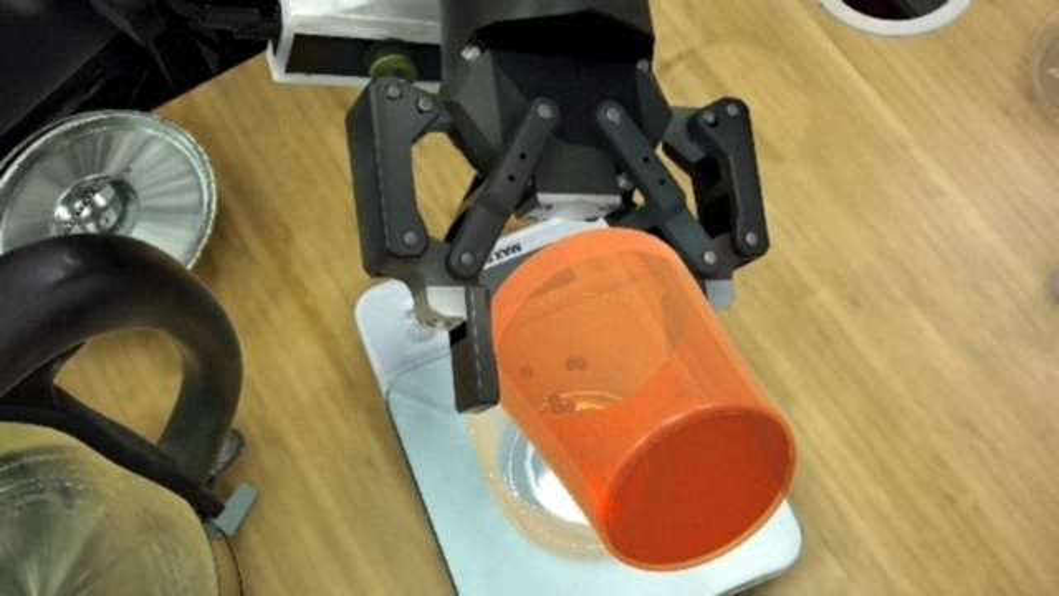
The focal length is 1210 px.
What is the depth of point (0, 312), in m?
0.359
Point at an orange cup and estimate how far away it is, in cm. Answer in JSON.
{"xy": [576, 346], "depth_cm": 34.3}
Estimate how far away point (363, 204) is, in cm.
38.2
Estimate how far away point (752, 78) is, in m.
0.637
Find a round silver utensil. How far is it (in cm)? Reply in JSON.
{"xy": [32, 139], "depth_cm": 61.8}
